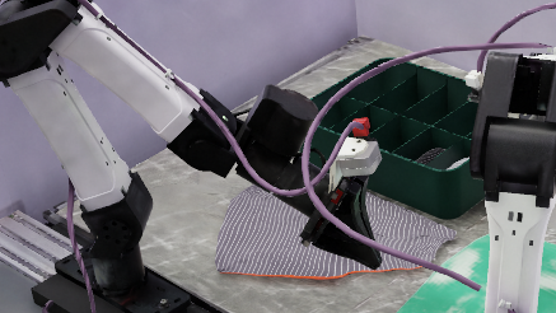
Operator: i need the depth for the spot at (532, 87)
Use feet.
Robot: Roughly 4.2 feet from the viewpoint.
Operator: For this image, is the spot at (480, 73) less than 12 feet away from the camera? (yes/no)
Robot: Yes.
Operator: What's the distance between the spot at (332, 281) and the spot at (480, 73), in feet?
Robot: Best guess: 1.1 feet.
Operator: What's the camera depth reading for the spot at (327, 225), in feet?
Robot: Estimated at 5.3 feet.
